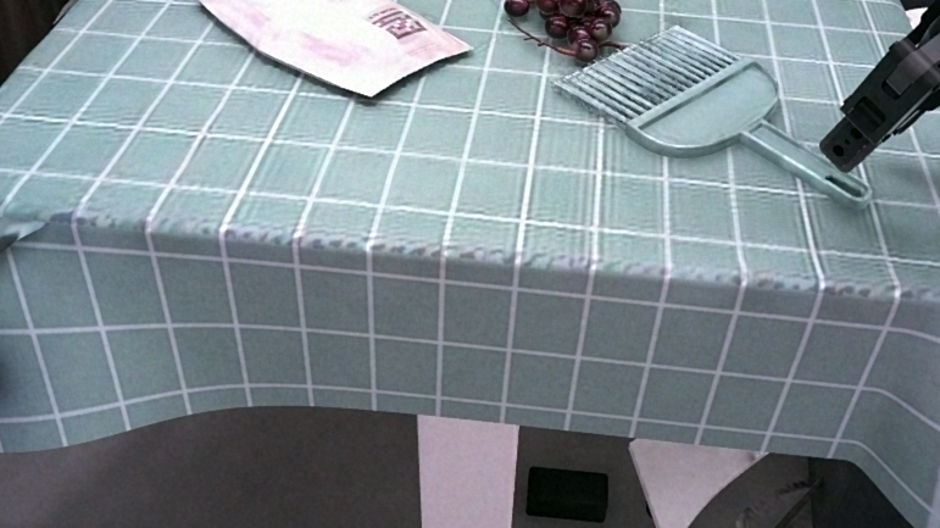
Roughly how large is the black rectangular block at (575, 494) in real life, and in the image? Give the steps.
Real size ≈ 9.9 cm
Opposite edges: (526, 490), (608, 498)
Apparent size = √((608 - 526)² + (498 - 490)²) = 82 px
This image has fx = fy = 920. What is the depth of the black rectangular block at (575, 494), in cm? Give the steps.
Depth = focal length · real size / apparent size = 920 · 9.9 / 82 = 111.1 cm
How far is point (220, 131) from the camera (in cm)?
53.9
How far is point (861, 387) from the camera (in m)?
0.504
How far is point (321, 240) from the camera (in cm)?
47.3
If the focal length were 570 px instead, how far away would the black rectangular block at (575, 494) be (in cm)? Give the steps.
Depth = focal length · real size / apparent size = 570 · 9.9 / 82 = 68.8 cm
